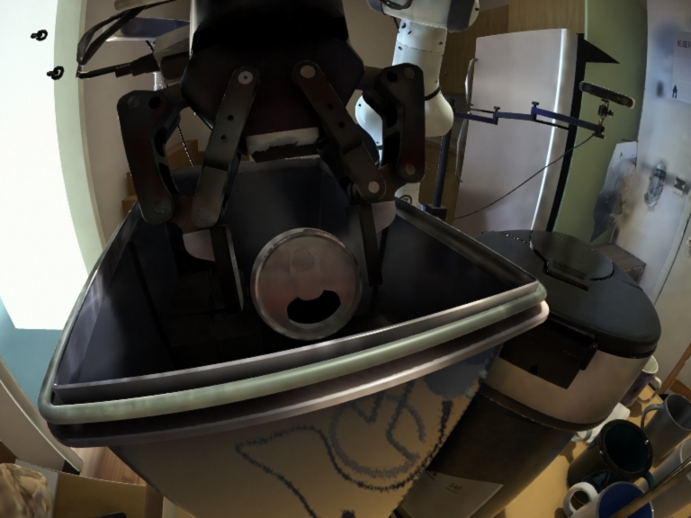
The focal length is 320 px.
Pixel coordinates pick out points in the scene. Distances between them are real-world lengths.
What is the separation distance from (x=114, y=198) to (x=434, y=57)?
1.764 m

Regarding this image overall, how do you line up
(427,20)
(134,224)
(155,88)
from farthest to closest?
(427,20)
(155,88)
(134,224)

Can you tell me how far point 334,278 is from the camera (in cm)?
14.6

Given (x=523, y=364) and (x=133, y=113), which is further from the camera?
(x=523, y=364)

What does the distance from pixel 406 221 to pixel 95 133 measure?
1.775 meters

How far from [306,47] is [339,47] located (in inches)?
0.60

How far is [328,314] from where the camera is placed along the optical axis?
0.535 feet

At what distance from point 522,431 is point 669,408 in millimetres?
511

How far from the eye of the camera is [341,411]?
0.265 ft

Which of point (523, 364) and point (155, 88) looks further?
point (155, 88)

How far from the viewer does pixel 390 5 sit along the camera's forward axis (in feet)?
1.228

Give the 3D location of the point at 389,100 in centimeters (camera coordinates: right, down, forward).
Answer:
(2.1, -7.5, 13.8)

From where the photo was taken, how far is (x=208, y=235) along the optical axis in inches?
4.89

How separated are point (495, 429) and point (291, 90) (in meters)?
0.229

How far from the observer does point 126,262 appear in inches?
4.53

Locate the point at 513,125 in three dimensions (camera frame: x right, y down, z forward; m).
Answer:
(0.889, -0.708, 1.432)

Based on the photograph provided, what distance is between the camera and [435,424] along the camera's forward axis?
0.117m

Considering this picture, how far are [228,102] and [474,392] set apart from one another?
0.153m

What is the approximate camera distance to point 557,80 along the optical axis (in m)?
1.073

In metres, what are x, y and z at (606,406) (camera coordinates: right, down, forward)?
(0.154, 0.087, 0.130)

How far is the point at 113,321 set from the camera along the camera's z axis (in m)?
0.089

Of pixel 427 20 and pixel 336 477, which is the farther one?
pixel 427 20

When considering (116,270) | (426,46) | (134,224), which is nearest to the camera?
(116,270)
